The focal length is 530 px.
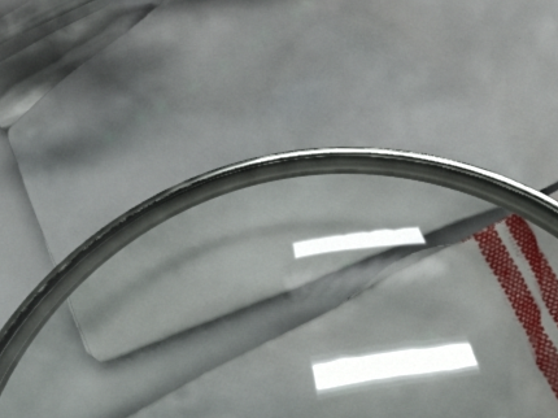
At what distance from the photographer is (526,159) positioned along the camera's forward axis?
0.697 feet

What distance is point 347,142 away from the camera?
0.722 ft

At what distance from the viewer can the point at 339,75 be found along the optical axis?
0.226 metres

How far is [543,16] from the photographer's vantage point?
8.93 inches

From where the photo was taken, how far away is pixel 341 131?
22.1 cm

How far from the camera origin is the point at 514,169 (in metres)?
0.212

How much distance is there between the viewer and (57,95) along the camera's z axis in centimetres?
22.8

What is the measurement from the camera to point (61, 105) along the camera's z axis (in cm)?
22.7

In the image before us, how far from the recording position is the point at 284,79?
0.226 meters
